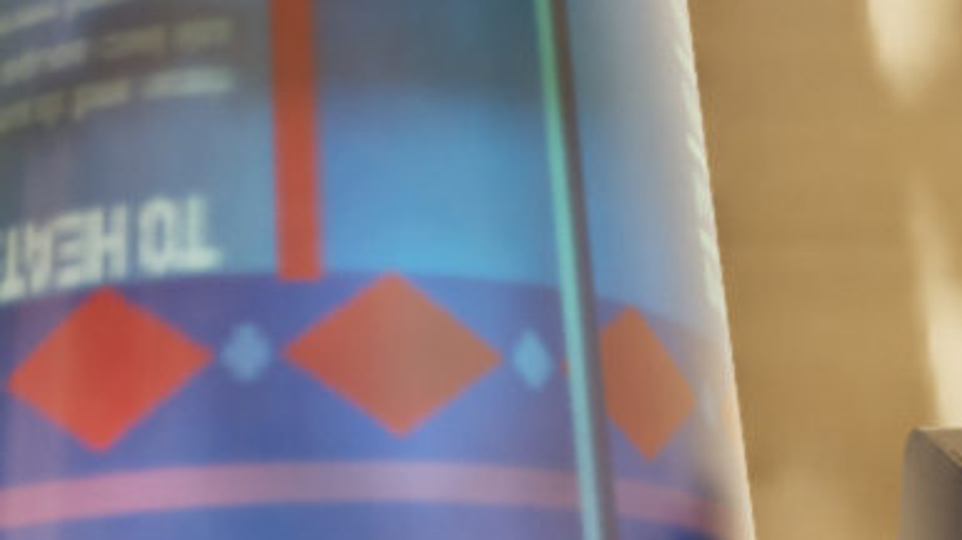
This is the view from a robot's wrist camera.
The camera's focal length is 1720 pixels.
(1) How far is the spot at pixel 955,303 laterally from where the fingertips are (cm)?
Solution: 6.9 to the right
(2) whats the distance to the spot at pixel 708,6 from the gripper fingers
Report lengths in cm.
Solution: 8.5
(3) How far must the end effector move forward until its tips are level with the spot at pixel 955,303 (cm)?
Solution: 4.2
